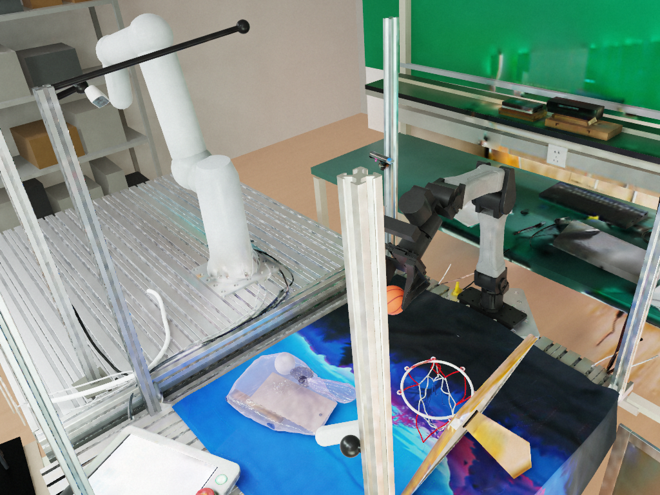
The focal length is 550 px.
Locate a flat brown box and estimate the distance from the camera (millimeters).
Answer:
(541,113), 2097 millimeters

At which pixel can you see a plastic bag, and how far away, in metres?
(262, 388), 1.377 metres

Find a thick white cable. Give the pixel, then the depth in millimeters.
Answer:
(168,331), 1533 millimeters

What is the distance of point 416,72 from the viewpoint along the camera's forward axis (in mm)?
2758

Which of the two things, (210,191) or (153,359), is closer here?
(153,359)

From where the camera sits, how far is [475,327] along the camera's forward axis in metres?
1.537

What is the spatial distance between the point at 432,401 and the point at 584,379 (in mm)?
388

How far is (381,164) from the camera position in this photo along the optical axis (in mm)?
1626

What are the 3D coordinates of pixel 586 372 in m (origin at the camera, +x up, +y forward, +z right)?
(-0.318, 1.406, 0.653)

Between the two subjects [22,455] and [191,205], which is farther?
[191,205]

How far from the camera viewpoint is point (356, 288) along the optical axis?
55.8 cm

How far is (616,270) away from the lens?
172.8 cm

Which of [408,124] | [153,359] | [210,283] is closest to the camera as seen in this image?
[153,359]

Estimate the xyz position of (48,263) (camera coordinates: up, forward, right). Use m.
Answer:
(-0.036, 1.223, -0.624)

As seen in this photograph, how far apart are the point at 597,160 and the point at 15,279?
7.030 feet

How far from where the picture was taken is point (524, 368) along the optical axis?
1427 millimetres

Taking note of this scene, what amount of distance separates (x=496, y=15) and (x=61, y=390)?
2118 millimetres

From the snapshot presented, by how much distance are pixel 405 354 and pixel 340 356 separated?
17.7cm

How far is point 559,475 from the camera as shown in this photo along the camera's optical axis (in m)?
1.190

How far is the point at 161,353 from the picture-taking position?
145.9cm
